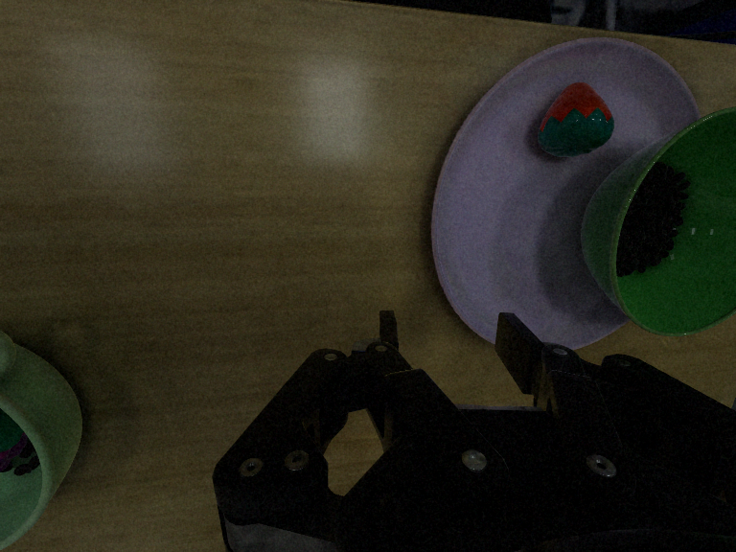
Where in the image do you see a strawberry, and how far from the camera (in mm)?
[578, 115], 216 mm

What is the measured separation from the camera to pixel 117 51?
0.20 meters

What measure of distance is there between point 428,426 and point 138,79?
253 millimetres

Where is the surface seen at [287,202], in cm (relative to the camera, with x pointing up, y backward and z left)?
(5.3, -23.8, 5.9)

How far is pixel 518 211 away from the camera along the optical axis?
0.27 meters

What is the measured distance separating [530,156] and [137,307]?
321 millimetres

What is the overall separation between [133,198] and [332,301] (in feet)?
0.51

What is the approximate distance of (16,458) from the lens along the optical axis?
0.25m

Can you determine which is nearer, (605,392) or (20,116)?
(605,392)

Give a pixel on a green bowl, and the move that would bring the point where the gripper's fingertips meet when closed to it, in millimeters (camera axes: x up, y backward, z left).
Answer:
(700, 149), offset (123, -80, -215)

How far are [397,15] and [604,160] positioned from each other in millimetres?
202

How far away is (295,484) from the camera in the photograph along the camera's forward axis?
68mm

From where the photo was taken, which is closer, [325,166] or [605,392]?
[605,392]

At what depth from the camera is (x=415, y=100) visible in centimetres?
23.5

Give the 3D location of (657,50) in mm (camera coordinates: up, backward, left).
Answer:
(179, -259, -230)

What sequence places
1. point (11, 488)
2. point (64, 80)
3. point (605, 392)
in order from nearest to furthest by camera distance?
1. point (605, 392)
2. point (64, 80)
3. point (11, 488)

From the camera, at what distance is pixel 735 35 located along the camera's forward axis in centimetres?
41.8

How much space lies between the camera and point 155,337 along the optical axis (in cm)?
24.7

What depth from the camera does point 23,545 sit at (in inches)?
10.76
